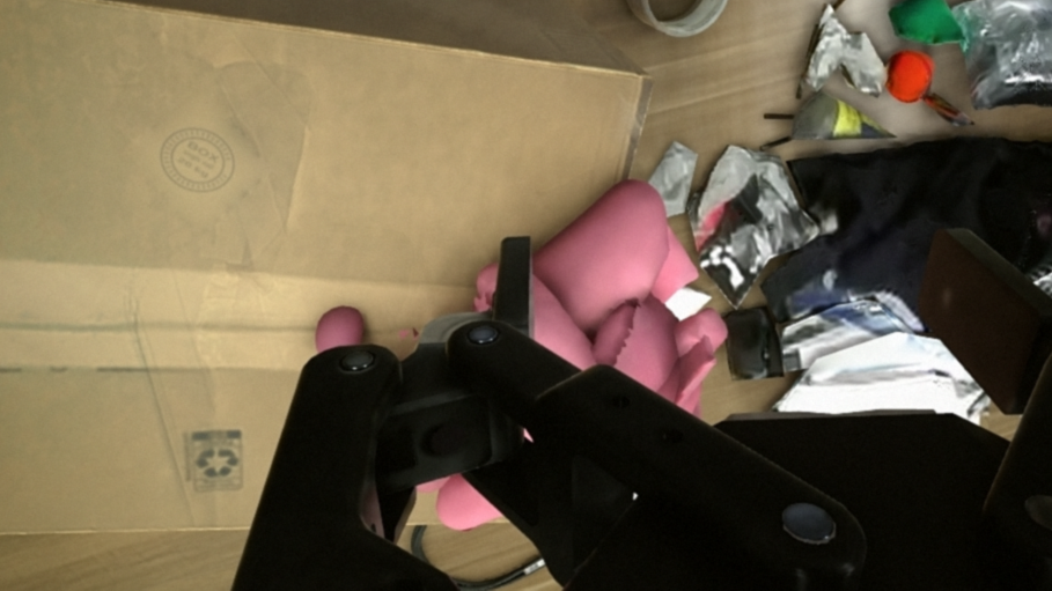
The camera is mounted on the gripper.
1. Please check if the foil wrapper's width goes beyond 7.8 in.
[A] Yes
[B] No
[B]
2. What distance is the black cloth seen at column 986, row 179 from the camera at?
[A] 3.3 in
[B] 32.2 in
[C] 15.1 in
[D] 7.1 in
[B]
